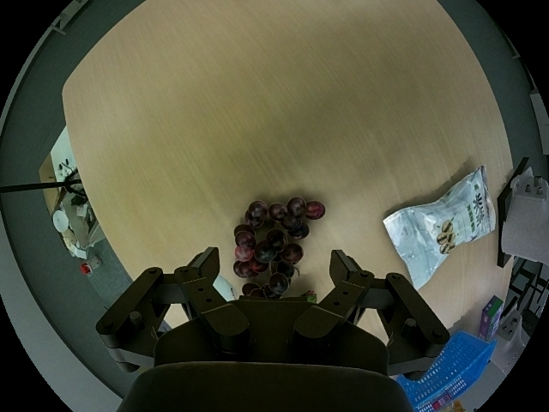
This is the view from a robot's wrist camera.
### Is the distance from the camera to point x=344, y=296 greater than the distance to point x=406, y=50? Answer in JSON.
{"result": false}

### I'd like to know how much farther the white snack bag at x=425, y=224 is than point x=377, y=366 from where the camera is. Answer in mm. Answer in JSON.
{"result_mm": 141}

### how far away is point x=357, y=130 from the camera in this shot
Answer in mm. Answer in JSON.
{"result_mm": 187}

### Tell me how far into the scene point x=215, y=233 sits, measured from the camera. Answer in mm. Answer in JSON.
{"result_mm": 206}

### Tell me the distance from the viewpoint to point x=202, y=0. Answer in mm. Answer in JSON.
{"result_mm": 151}

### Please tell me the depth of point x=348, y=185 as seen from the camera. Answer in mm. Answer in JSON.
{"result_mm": 197}

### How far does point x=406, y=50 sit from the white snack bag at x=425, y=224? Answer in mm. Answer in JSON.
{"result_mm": 229}

